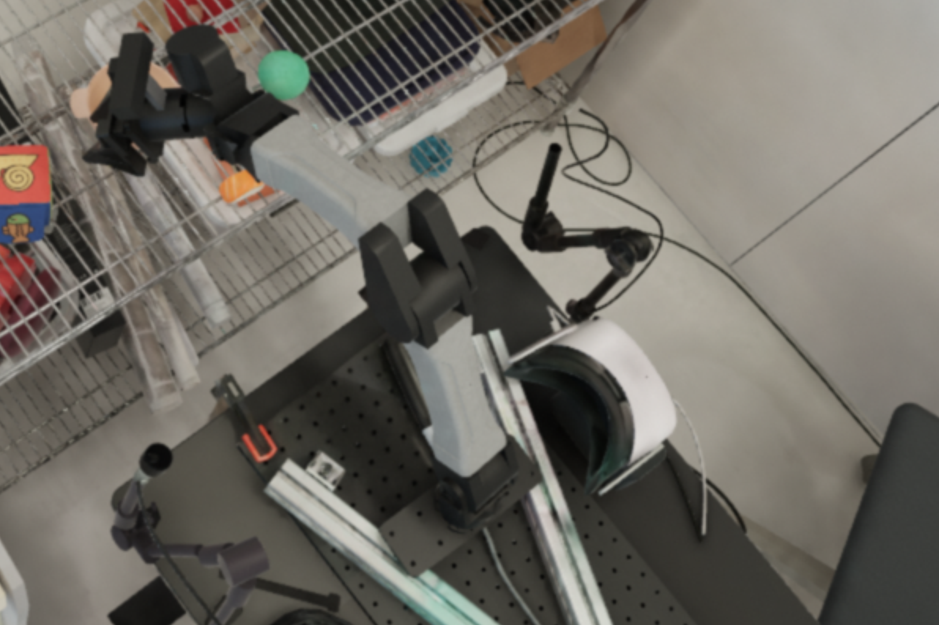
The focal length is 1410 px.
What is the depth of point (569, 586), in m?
1.625
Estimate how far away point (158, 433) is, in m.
2.416
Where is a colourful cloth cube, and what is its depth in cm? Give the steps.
Location: (14, 199)
Edge pixels: (15, 145), (15, 243)
Size in pixels = 243 - 145 = 98 px
Actual size: about 12.1 cm
Depth = focal length * actual size / size in pixels = 1410 * 12.1 / 98 = 174.1 cm
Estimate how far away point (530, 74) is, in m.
2.486
